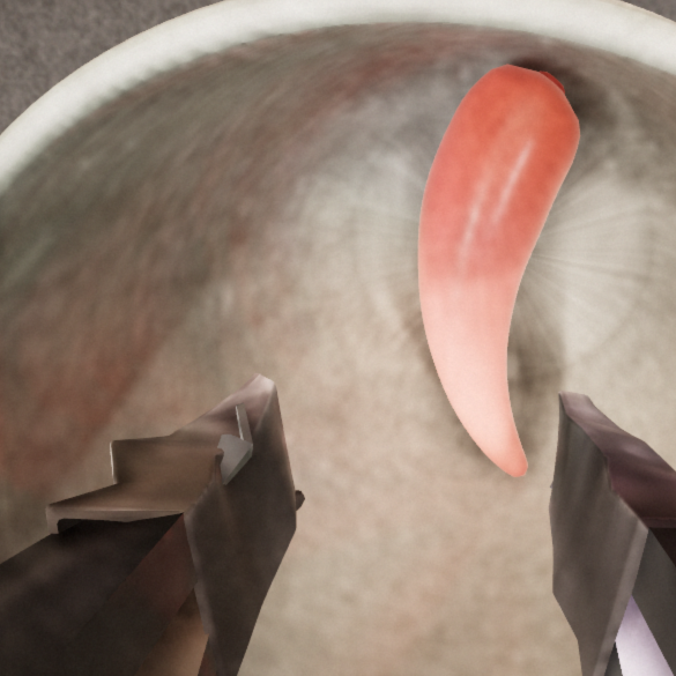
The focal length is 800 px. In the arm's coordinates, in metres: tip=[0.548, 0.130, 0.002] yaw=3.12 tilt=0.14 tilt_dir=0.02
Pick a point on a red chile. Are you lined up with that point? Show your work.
Red chile: pixel (484, 178)
Where the gripper would land: (454, 303)
Gap right in the picture ≈ 0.005 m
Gap up in the picture ≈ 0.020 m
Picture right, in the arm's axes = (cos(yaw), sin(yaw)) = (cos(3.12), sin(3.12)) = (-1.000, 0.022)
Picture up, in the arm's axes = (-sin(yaw), cos(yaw)) = (-0.022, -1.000)
Move = gap right · picture right + gap up · picture up = 0.005 · (-1.000, 0.022) + 0.020 · (-0.022, -1.000) = (-0.005, -0.020) m
Goal = tip + move = (0.548, 0.130) + (-0.005, -0.020) = (0.543, 0.110) m
Distance to move = √((-0.005)² + (-0.020)²) = 0.021 m
Lined up (within 0.02 m)? 0.021 ≥ 0.02, so no
